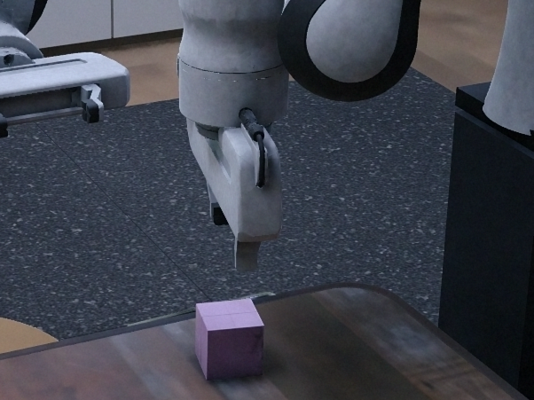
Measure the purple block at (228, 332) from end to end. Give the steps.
Actual size ≈ 6.8 cm
Endpoints: (226, 300), (233, 377)
Apparent size = sqrt((233 - 226)^2 + (377 - 300)^2) = 77 px
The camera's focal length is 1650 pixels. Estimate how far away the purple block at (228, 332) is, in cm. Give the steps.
Distance = focal length * actual size / apparent size = 1650 * 6.8 / 77 = 145.7 cm
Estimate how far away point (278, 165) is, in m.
1.256
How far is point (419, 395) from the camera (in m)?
1.389
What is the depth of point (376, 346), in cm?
146.4
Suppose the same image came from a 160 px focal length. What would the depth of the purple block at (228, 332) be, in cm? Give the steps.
Distance = focal length * actual size / apparent size = 160 * 6.8 / 77 = 14.1 cm
